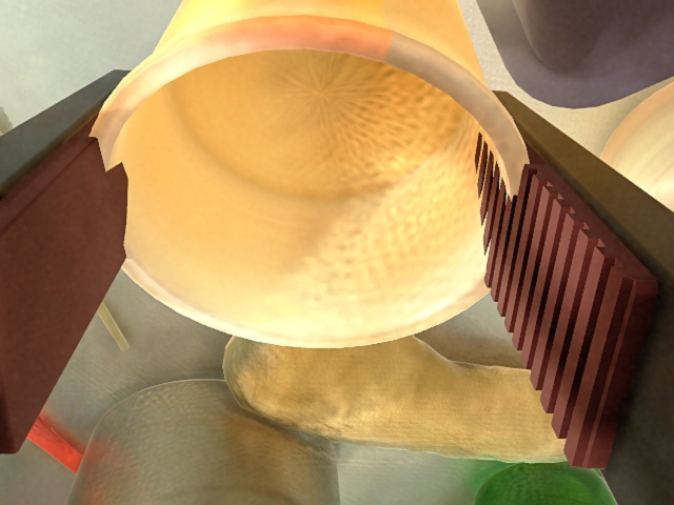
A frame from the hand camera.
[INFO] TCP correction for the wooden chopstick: 4.4 inches left, 6.9 inches down
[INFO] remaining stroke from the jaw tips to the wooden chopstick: 8.3 inches
